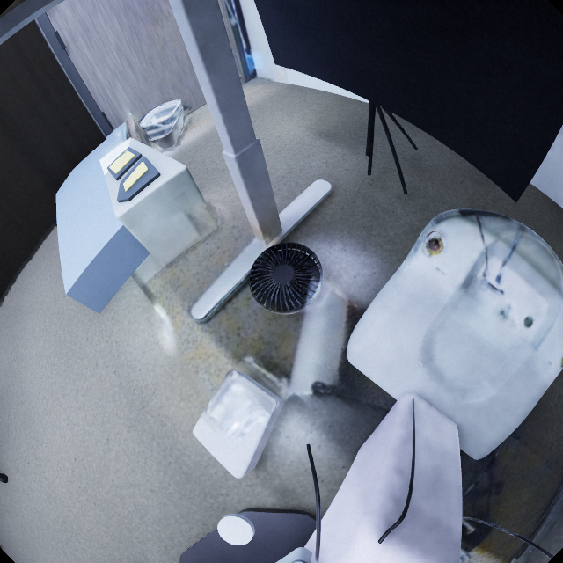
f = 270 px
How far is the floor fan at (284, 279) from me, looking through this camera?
713mm
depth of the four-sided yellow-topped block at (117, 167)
733mm
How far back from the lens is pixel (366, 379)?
645mm
